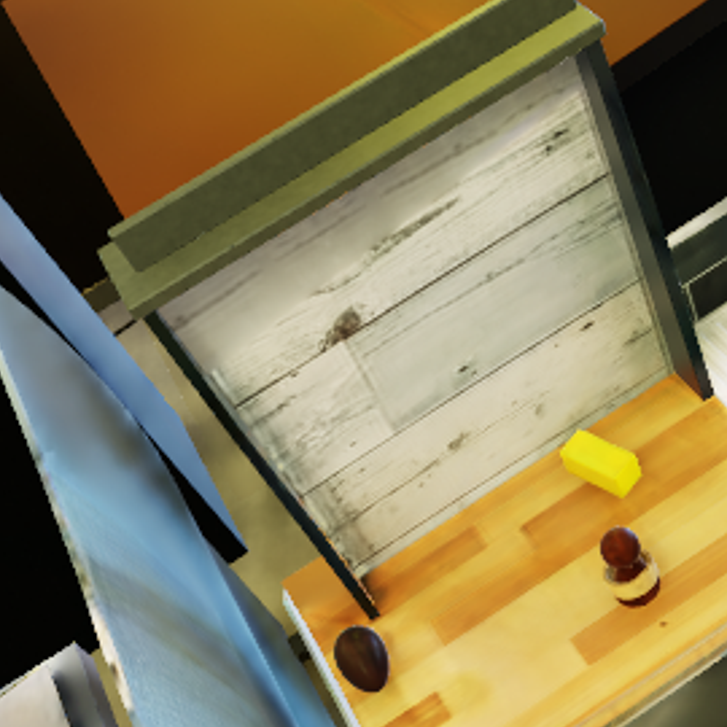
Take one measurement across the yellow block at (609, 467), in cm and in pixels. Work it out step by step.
Physical size ≈ 6.7 cm
Edges: (565, 446), (637, 480)
Size in the image = sqrt((637 - 565)^2 + (480 - 446)^2) = 80 px
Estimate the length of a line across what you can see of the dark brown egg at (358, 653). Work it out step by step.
Physical size ≈ 5.4 cm
Edges: (339, 634), (387, 682)
Size in the image = sqrt((387 - 339)^2 + (682 - 634)^2) = 68 px
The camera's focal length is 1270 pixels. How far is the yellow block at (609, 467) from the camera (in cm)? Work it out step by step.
Depth = focal length * physical size / size in the image = 1270 * 6.7 / 80 = 106.4 cm
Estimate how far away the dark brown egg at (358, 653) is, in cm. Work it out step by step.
Depth = focal length * physical size / size in the image = 1270 * 5.4 / 68 = 100.9 cm
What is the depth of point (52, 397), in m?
1.14
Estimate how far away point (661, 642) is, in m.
0.96
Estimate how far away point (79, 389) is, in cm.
124.1
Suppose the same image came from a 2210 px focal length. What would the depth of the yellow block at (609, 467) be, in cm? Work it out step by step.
Depth = focal length * physical size / size in the image = 2210 * 6.7 / 80 = 185.1 cm
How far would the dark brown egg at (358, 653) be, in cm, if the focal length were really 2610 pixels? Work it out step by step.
Depth = focal length * physical size / size in the image = 2610 * 5.4 / 68 = 207.3 cm
